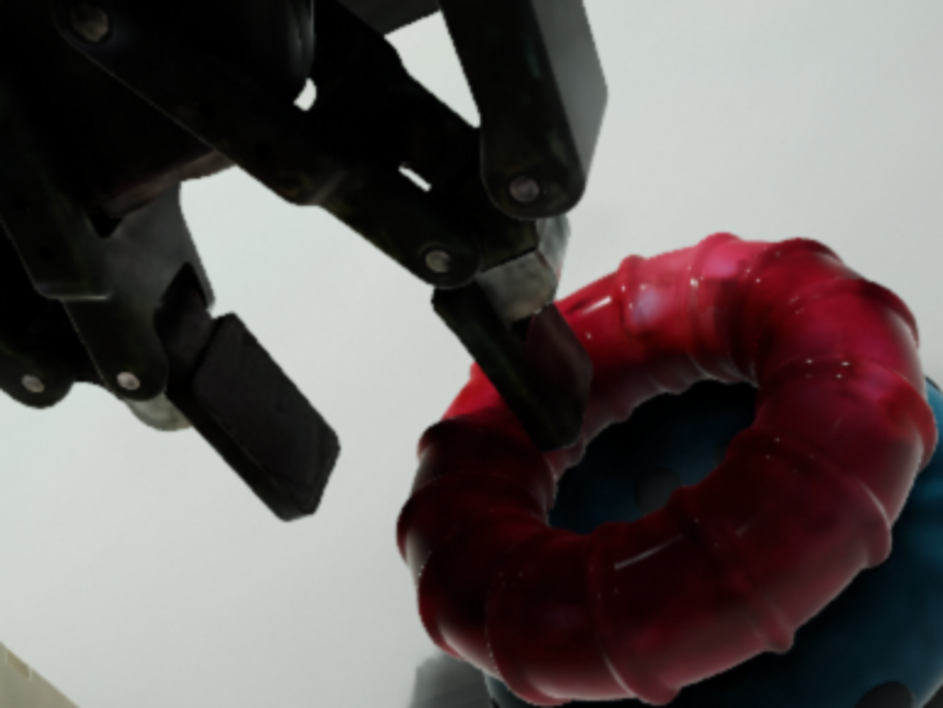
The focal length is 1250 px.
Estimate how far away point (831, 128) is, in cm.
34.0
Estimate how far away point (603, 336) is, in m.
0.231
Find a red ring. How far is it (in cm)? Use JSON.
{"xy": [838, 478], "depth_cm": 17.2}
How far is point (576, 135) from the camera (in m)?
0.169
